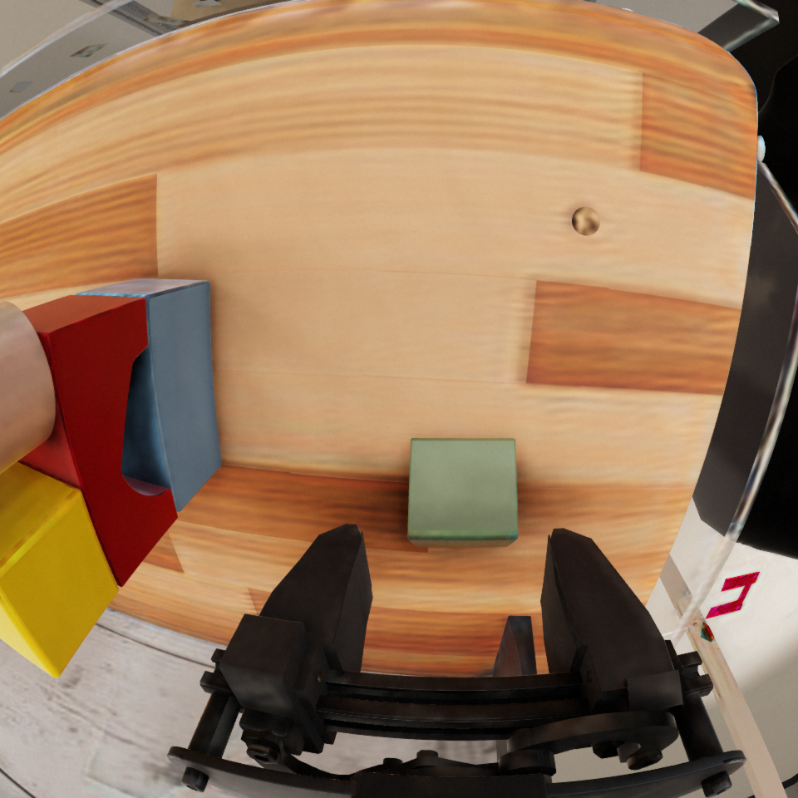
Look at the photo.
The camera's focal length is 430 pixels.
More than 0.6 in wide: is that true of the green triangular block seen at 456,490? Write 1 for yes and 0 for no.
1
